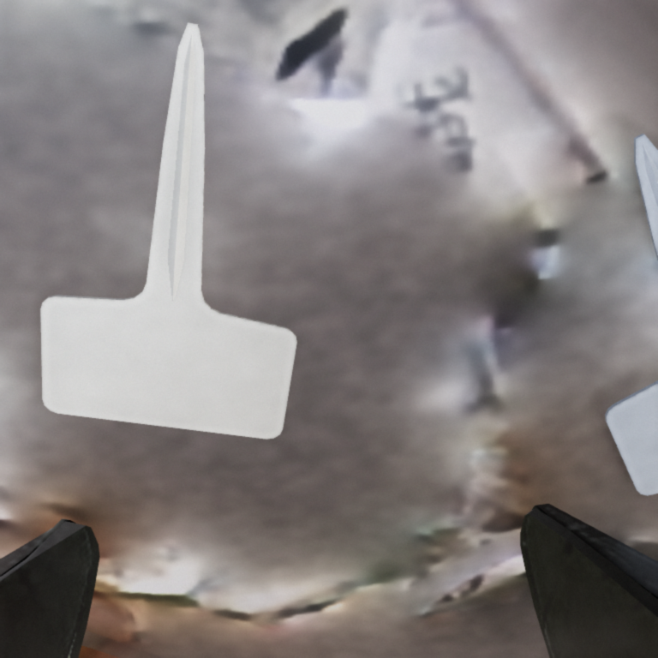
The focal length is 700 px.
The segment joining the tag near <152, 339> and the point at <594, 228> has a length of 0.110 meters.
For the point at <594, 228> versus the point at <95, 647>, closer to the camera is the point at <594, 228>.
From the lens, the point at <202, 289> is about 0.171 meters away.
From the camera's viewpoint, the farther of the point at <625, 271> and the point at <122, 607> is the point at <122, 607>.
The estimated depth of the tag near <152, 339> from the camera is 0.176 meters.
